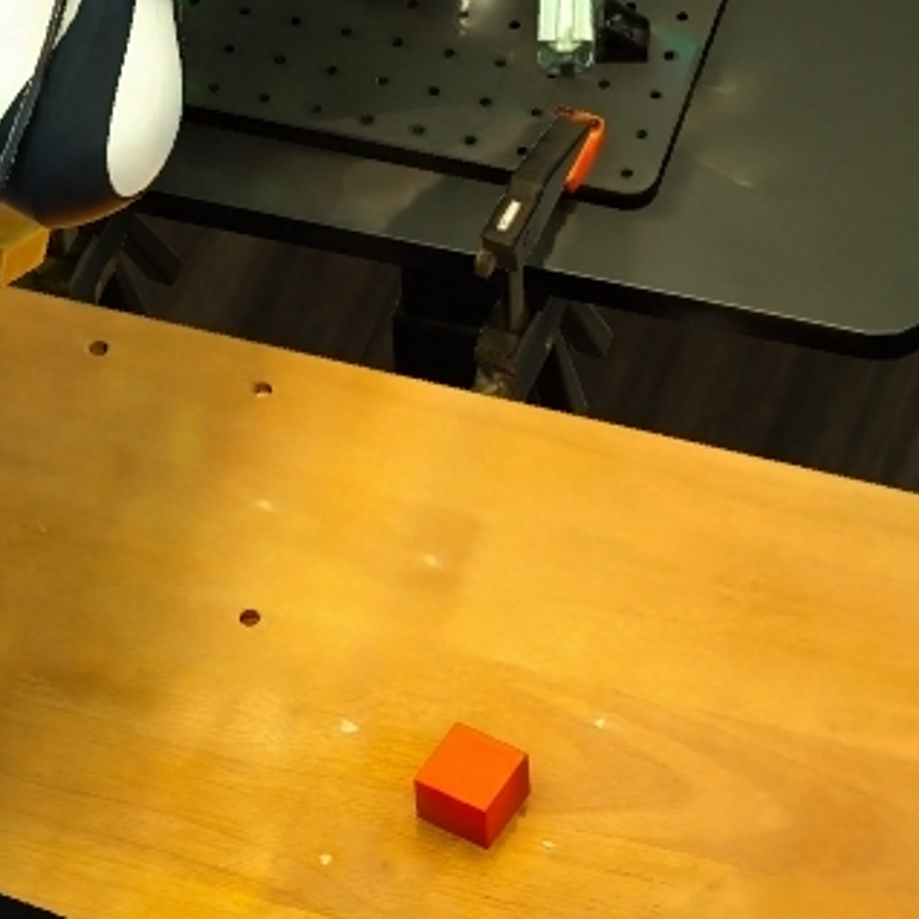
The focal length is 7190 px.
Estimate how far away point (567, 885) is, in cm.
312.9
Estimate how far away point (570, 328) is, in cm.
347.4
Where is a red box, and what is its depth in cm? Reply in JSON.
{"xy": [478, 767], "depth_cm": 313.6}
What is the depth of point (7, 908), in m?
2.125
